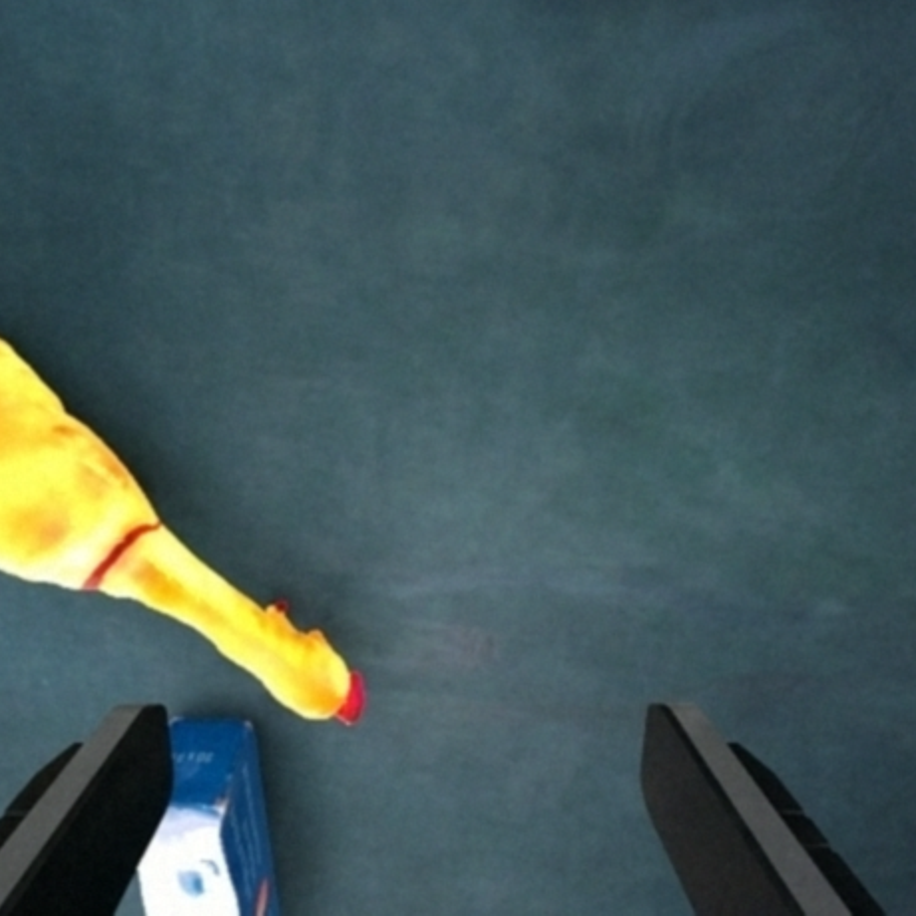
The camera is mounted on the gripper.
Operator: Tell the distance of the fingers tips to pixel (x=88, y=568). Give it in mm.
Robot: About 173 mm.
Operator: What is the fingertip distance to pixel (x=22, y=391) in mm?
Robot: About 210 mm.
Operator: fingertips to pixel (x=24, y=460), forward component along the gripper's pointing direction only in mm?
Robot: About 98 mm.
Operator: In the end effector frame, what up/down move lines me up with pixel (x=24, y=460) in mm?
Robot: Up by 20 mm.
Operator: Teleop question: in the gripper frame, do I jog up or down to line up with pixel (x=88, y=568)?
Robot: Down.
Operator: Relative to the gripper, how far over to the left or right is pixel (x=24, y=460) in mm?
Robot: Left by 156 mm.
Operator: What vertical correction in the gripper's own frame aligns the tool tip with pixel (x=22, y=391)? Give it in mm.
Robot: Up by 46 mm.
